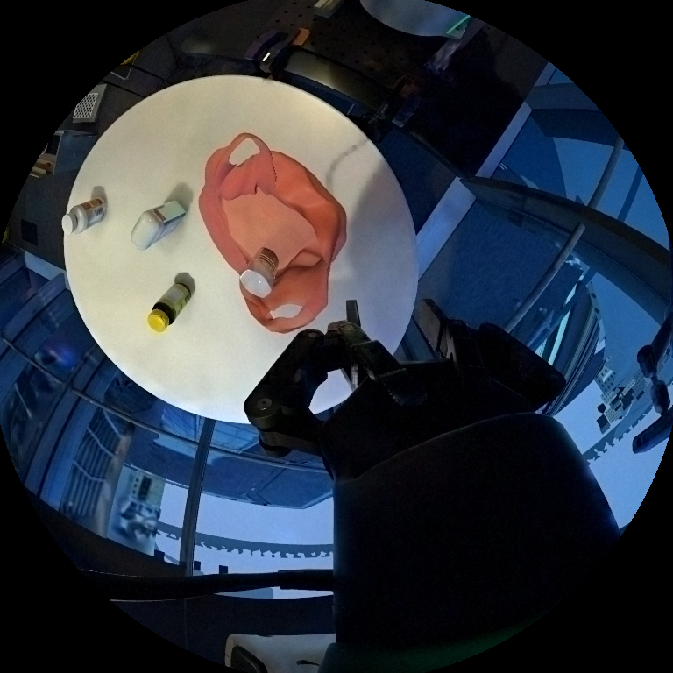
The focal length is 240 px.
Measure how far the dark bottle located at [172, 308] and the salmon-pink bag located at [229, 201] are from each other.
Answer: That's roughly 20.6 cm.
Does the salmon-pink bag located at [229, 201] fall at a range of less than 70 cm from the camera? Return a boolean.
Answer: True
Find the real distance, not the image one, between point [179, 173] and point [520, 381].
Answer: roughly 48.9 cm
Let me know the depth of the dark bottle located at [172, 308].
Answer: About 35.1 cm from the camera.
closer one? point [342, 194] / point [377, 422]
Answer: Point [377, 422] is the nearer one.
